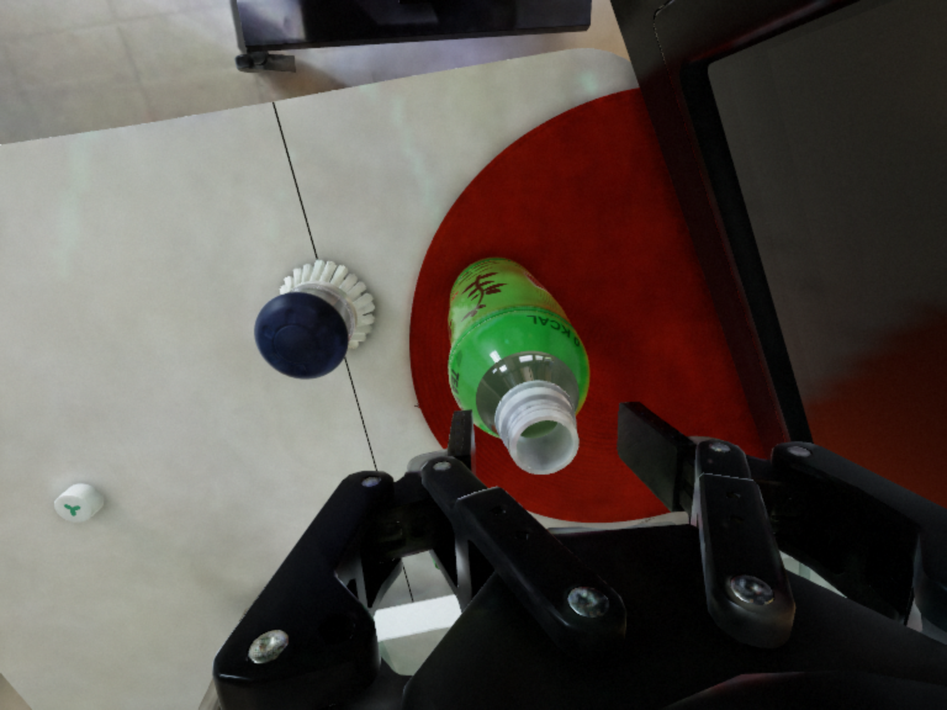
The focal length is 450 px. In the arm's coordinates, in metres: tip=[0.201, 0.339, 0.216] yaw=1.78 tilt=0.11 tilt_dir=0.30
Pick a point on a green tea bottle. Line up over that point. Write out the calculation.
Green tea bottle: at (502, 382)
Going straight down, the gripper lands at: (495, 296)
Error right in the picture: about -0.013 m
Error up in the picture: about 0.010 m, after correcting for the viewing angle (in raw pixels, the point is below the landing spot)
Picture right, in the arm's axes = (cos(yaw), sin(yaw)) = (cos(1.78), sin(1.78)) = (-0.208, 0.978)
Picture up, in the arm's axes = (-sin(yaw), cos(yaw)) = (-0.978, -0.208)
Move = error right * picture right + error up * picture up = -0.013 * (-0.208, 0.978) + 0.010 * (-0.978, -0.208) = (-0.007, -0.015) m
Goal = tip + move = (0.201, 0.339) + (-0.007, -0.015) = (0.194, 0.324) m
Length of the move = sqrt((-0.007)^2 + (-0.015)^2) = 0.017 m
Lined up to begin with (within 0.02 m)? 0.017 < 0.02, so yes
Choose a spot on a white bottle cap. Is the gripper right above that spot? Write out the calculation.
White bottle cap: at (79, 497)
Going straight down, the gripper lands at: (495, 296)
Error right in the picture: about -0.365 m
Error up in the picture: about -0.150 m
Picture right, in the arm's axes = (cos(yaw), sin(yaw)) = (cos(1.78), sin(1.78)) = (-0.208, 0.978)
Picture up, in the arm's axes = (-sin(yaw), cos(yaw)) = (-0.978, -0.208)
Move = error right * picture right + error up * picture up = -0.365 * (-0.208, 0.978) + (-0.150) * (-0.978, -0.208) = (0.223, -0.326) m
Goal = tip + move = (0.201, 0.339) + (0.223, -0.326) = (0.424, 0.013) m
Length of the move = sqrt(0.223^2 + (-0.326)^2) = 0.395 m
Lined up (within 0.02 m)? 0.395 >= 0.02, so no
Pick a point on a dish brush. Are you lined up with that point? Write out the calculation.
Dish brush: at (329, 324)
Going straight down, the gripper lands at: (495, 296)
Error right in the picture: about -0.110 m
Error up in the picture: about 0.007 m, after correcting for the viewing angle (in raw pixels, the point is below the landing spot)
Picture right, in the arm's axes = (cos(yaw), sin(yaw)) = (cos(1.78), sin(1.78)) = (-0.208, 0.978)
Picture up, in the arm's axes = (-sin(yaw), cos(yaw)) = (-0.978, -0.208)
Move = error right * picture right + error up * picture up = -0.110 * (-0.208, 0.978) + 0.007 * (-0.978, -0.208) = (0.016, -0.109) m
Goal = tip + move = (0.201, 0.339) + (0.016, -0.109) = (0.217, 0.230) m
Length of the move = sqrt(0.016^2 + (-0.109)^2) = 0.110 m
Lined up (within 0.02 m)? 0.110 >= 0.02, so no
